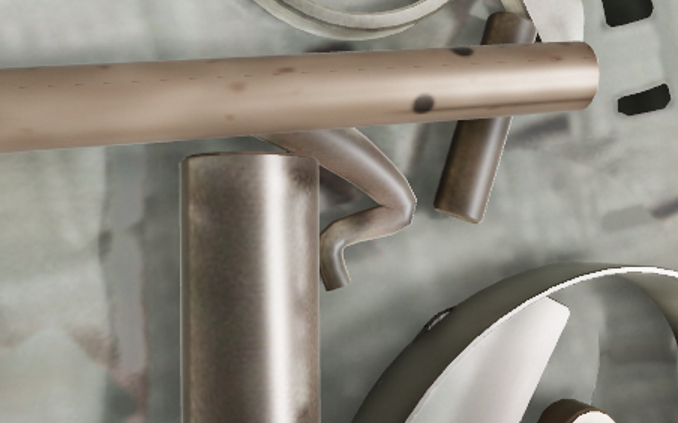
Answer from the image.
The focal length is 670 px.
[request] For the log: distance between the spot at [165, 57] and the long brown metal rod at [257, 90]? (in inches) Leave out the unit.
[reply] 1.6
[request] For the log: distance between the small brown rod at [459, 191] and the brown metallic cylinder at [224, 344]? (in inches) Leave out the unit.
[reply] 3.2
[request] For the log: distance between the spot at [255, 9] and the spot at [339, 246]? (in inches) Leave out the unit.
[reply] 2.9
